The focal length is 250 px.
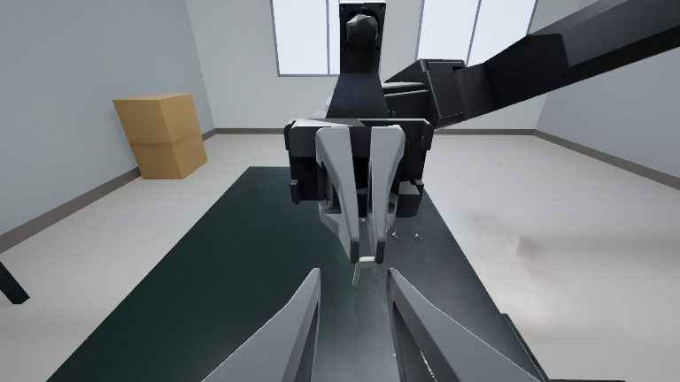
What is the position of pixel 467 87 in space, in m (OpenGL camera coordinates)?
(0.216, 0.175, -0.420)

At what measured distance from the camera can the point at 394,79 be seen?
398mm

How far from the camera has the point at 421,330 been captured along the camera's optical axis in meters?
0.072

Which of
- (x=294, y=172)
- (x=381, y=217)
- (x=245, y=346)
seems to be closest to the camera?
(x=245, y=346)

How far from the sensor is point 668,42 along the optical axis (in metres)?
0.269

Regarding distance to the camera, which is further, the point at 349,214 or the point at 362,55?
the point at 362,55

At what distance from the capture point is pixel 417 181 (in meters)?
0.190

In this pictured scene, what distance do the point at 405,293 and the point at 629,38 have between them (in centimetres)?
41.1

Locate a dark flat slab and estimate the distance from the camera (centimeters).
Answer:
(543, 376), 29.6 centimeters

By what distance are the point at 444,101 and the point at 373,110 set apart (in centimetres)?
25.0

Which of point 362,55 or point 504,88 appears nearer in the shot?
point 362,55

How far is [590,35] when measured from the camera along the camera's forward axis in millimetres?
296

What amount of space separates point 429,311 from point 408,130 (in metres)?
0.128

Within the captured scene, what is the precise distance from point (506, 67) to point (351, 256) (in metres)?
0.446

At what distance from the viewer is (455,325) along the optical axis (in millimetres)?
70

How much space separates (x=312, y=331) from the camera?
100 mm

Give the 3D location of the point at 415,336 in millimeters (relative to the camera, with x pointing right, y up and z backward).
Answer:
(24, -46, -78)

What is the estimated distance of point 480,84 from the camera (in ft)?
1.397
